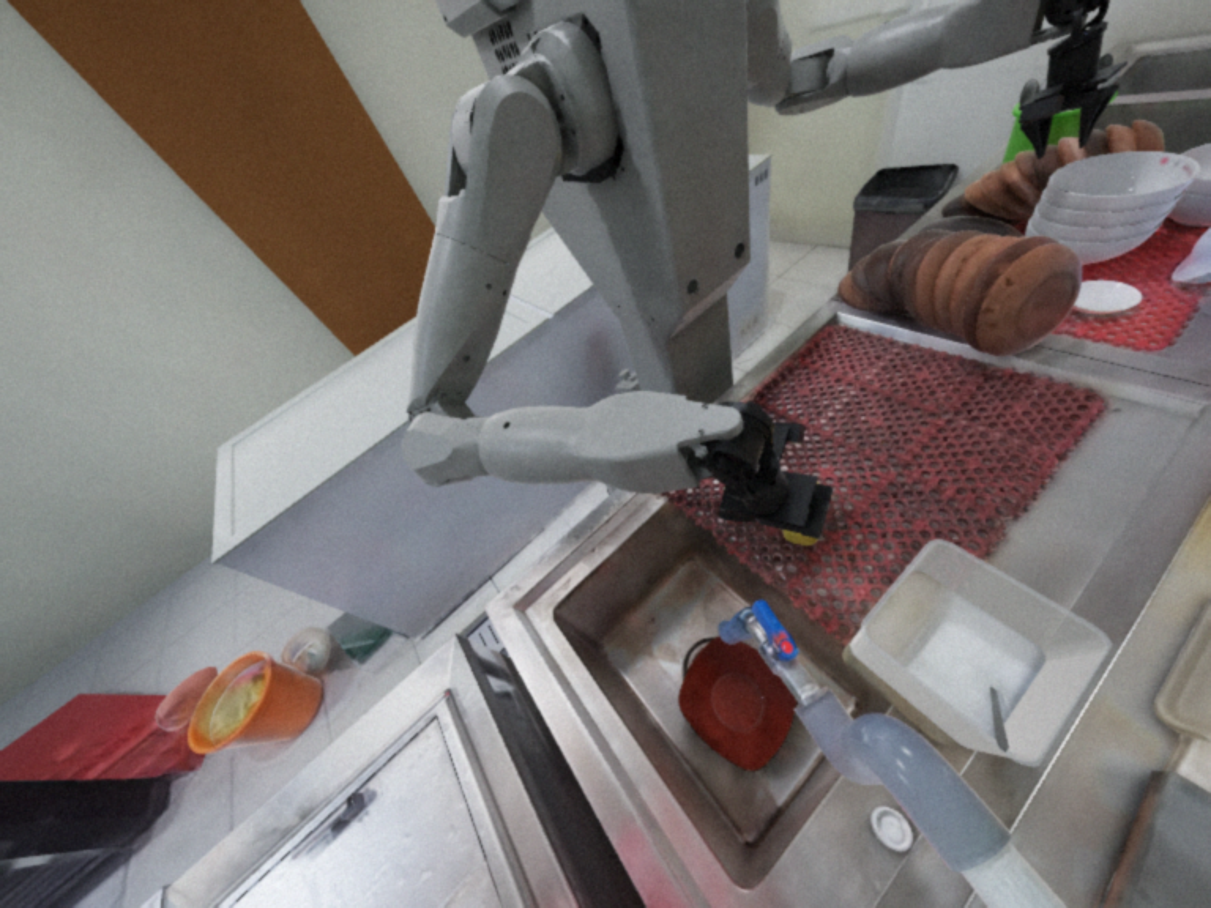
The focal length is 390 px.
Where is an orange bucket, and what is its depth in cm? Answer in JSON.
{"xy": [248, 684], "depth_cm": 144.2}
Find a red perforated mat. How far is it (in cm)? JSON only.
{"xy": [844, 344], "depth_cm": 81.4}
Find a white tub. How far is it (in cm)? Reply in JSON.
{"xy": [937, 604], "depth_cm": 43.4}
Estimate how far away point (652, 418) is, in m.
0.399
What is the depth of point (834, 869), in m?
0.394
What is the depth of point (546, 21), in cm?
48.6
